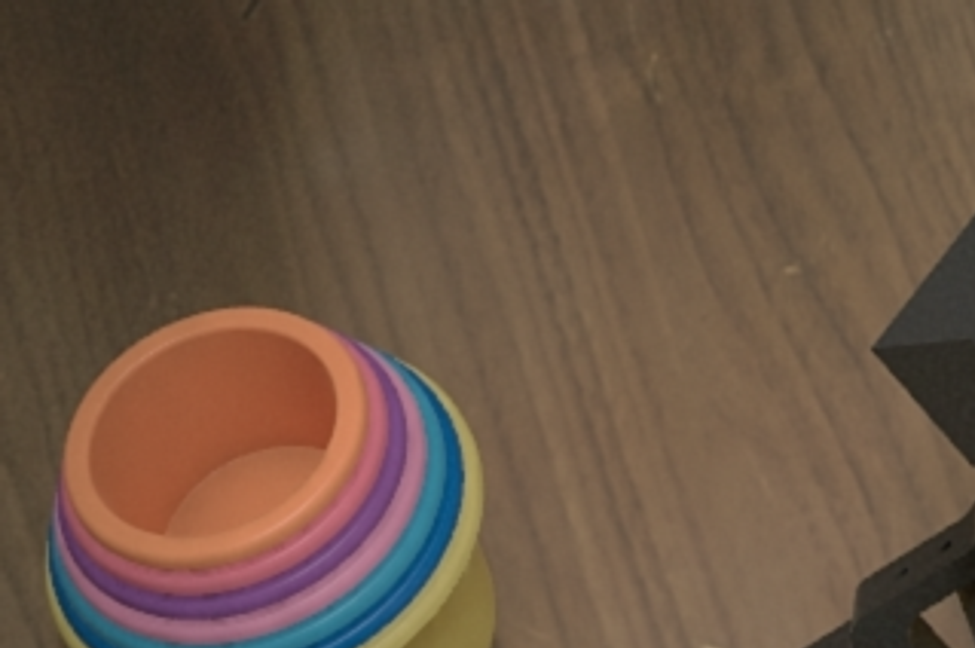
For my lab report, what is the width of the orange cup at (x=157, y=426)?
=> Somewhere near 2 in.
